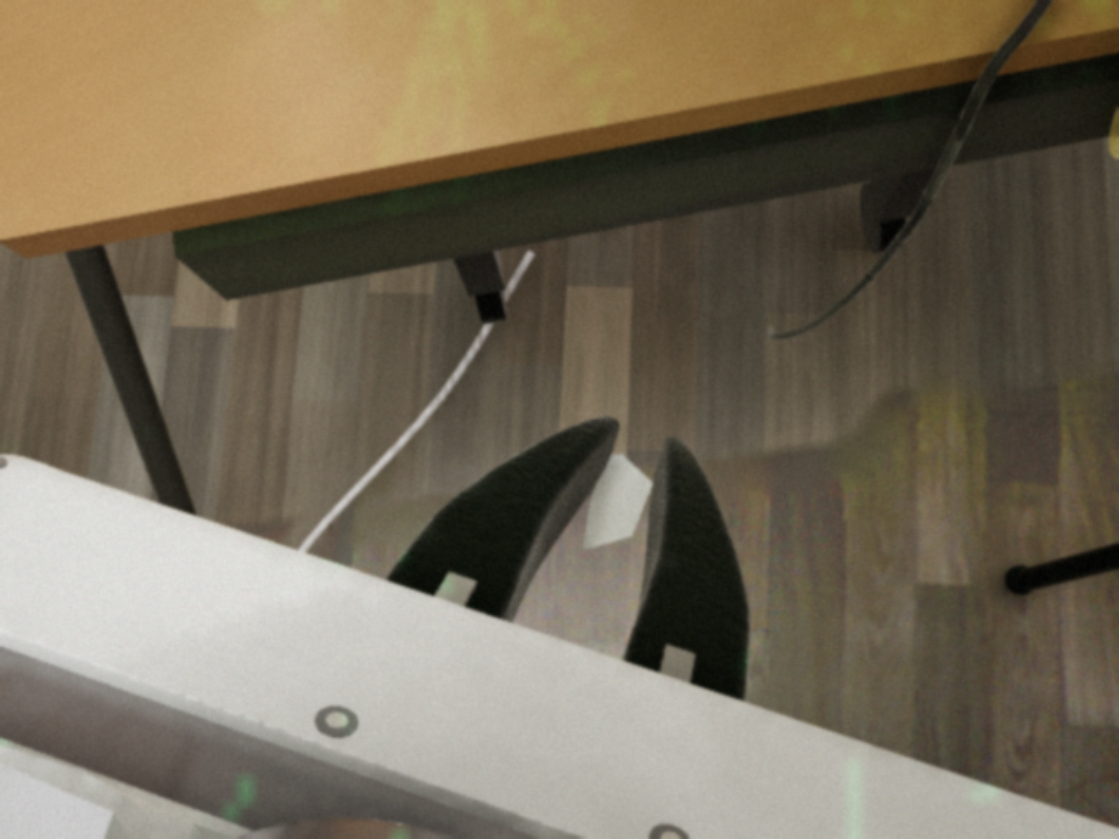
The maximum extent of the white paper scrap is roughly two centimetres.
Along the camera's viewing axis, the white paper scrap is twenty-seven centimetres out.
